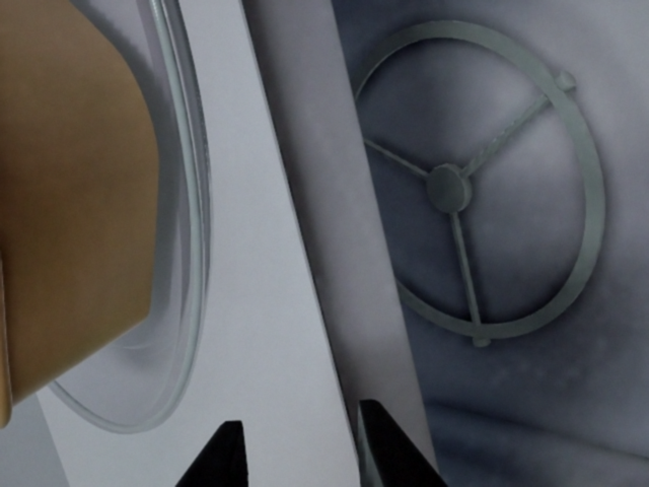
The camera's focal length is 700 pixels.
My fingers need to get to point (x=294, y=270). Left or right, up or down, forward or back, by how much each?

The TCP reaches point (x=294, y=270) after a tool-frame translation of 0.1 cm to the left, 0.0 cm up and 5.4 cm forward.

Robot self-check: advance 40 cm in gripper direction; still short of the turntable roller ring at (x=446, y=181)?

No.

Estimate the straight-line distance from the gripper tips to the glass turntable plate at (x=153, y=369).

Distance from the fingertips to the glass turntable plate at (x=153, y=369): 12.0 cm.

Sideways, where's the turntable roller ring at (x=446, y=181) compared to the fingertips?

The horizontal offset in the image from the tool tip to the turntable roller ring at (x=446, y=181) is 8.3 cm to the right.

Does reaching point (x=643, y=387) mean moving the hand left or right?

Aligning the TCP with point (x=643, y=387) requires a shift to the right.

